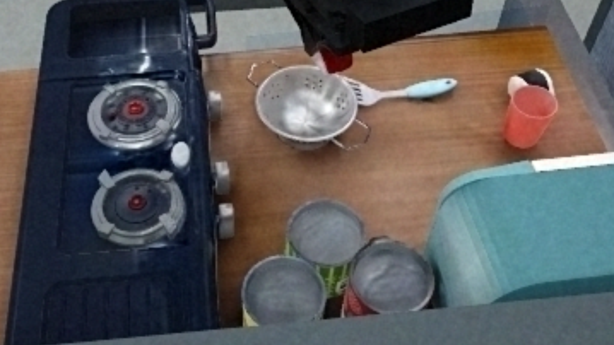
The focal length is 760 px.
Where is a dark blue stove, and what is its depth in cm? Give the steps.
Pixel: (122, 192)
Endpoints: (27, 160), (228, 187)
Span in the image = √((228 - 27)² + (187 - 160)²) = 203 px
Physical span ≈ 17.8 cm
Distance from the camera = focal length × physical span / span in the image = 760 × 17.8 / 203 = 66.6 cm
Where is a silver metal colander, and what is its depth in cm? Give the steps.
Pixel: (301, 110)
Endpoints: (254, 101), (357, 113)
Span in the image = √((357 - 254)² + (113 - 101)²) = 104 px
Physical span ≈ 9.8 cm
Distance from the camera = focal length × physical span / span in the image = 760 × 9.8 / 104 = 71.6 cm
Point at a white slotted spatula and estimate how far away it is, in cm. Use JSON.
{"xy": [368, 99], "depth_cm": 77.9}
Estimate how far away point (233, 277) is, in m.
0.645
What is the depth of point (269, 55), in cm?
82.8
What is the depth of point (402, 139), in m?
0.749
